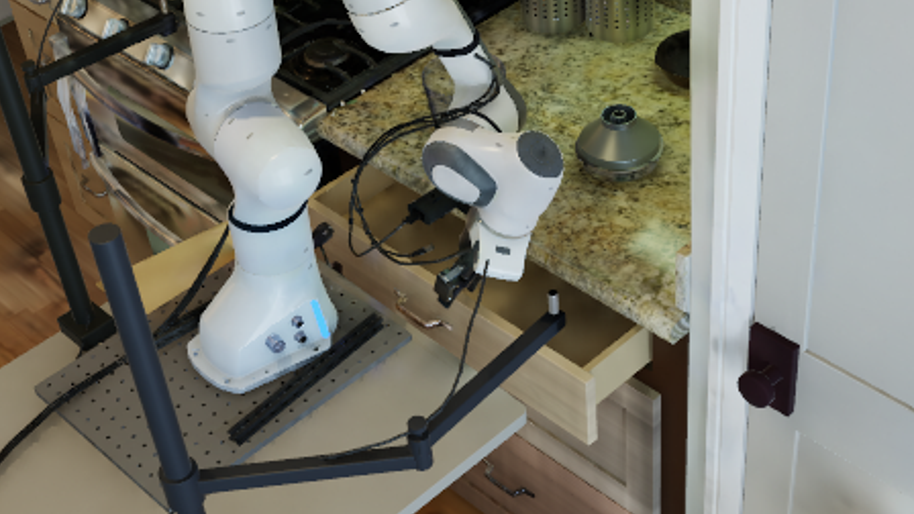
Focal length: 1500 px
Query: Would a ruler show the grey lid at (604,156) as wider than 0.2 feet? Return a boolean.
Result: true
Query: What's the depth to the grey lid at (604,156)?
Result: 8 feet
